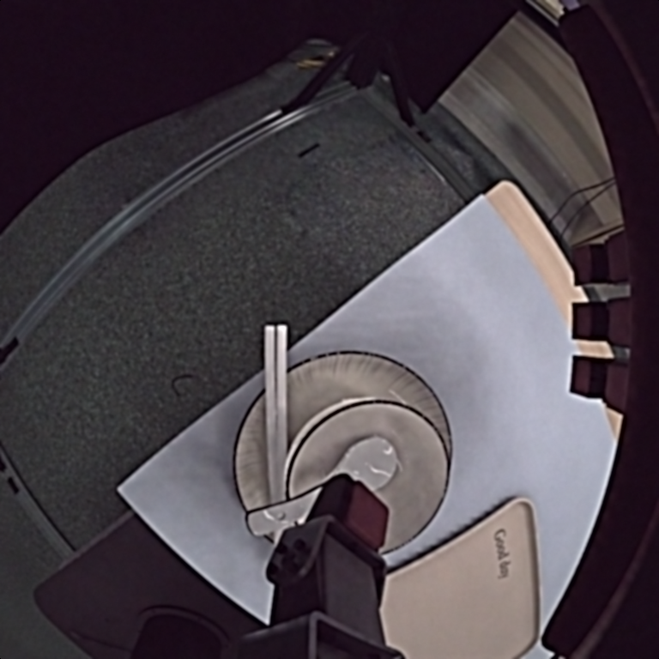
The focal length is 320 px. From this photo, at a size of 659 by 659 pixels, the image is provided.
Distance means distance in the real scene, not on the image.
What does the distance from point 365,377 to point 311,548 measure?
189 millimetres

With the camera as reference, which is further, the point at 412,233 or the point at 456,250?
the point at 412,233

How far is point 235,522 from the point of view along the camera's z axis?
23.9 cm

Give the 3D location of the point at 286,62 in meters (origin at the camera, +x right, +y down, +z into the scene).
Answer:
(-0.185, -1.141, 1.027)

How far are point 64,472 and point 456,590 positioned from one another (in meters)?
1.117

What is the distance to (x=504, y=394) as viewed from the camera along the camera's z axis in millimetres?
302

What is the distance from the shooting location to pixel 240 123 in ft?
3.138

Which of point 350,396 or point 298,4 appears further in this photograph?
point 298,4

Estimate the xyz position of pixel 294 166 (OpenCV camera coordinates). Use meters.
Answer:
(-0.116, -0.546, 0.973)

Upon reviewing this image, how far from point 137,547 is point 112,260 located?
809 millimetres

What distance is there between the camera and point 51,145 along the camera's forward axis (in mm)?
669

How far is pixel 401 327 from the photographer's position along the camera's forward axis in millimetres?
288

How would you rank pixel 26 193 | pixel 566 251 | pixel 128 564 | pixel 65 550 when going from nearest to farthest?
pixel 128 564 < pixel 65 550 < pixel 26 193 < pixel 566 251

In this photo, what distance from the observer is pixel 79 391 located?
765 mm

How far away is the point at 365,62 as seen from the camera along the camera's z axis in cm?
90.3

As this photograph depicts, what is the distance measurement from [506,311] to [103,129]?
1305 millimetres

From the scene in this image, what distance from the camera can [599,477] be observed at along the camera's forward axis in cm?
32.6
